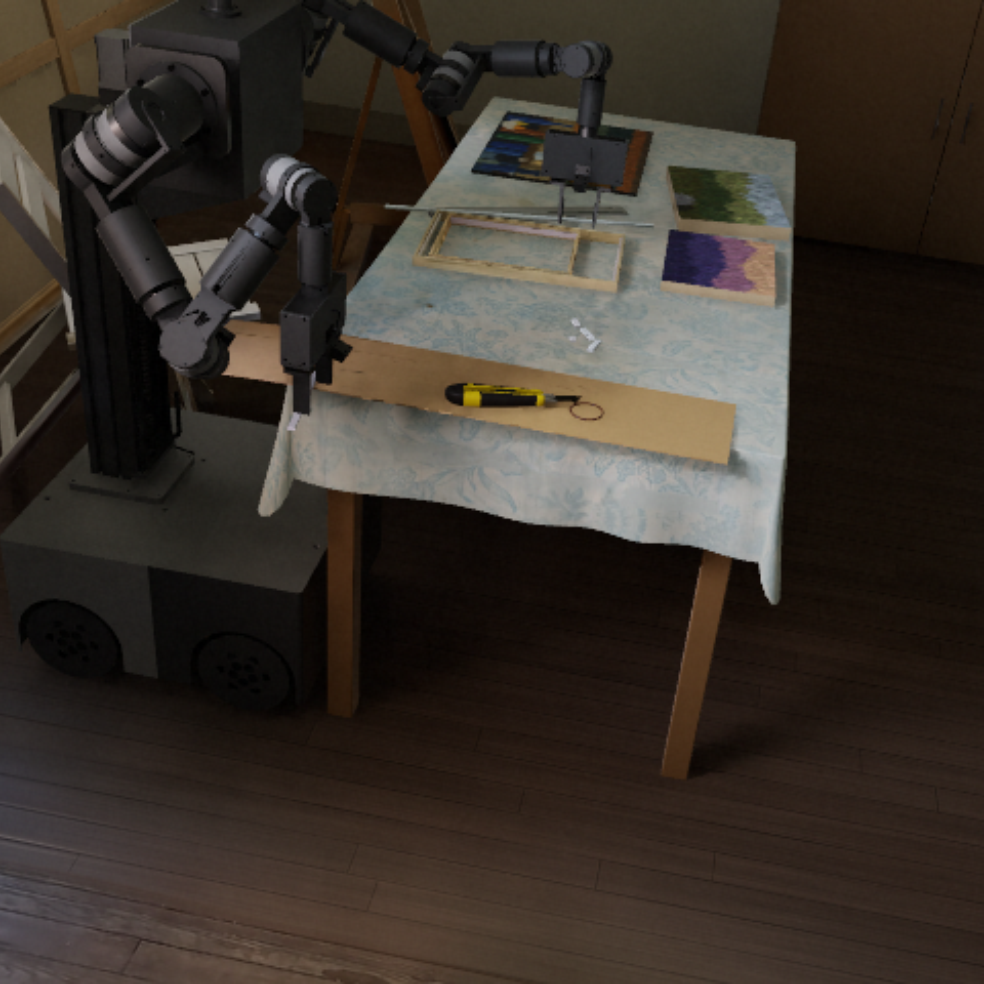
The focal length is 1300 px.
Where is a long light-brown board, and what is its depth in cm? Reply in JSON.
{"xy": [712, 429], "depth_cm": 206.5}
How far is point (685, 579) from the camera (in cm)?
303.5
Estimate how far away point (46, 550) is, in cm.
235.8
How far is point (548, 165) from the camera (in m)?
2.472
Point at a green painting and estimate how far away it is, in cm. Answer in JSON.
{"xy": [749, 206], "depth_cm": 285.9}
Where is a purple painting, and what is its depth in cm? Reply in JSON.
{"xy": [706, 255], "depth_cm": 261.9}
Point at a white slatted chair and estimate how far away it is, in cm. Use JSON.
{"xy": [7, 187], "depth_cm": 254.8}
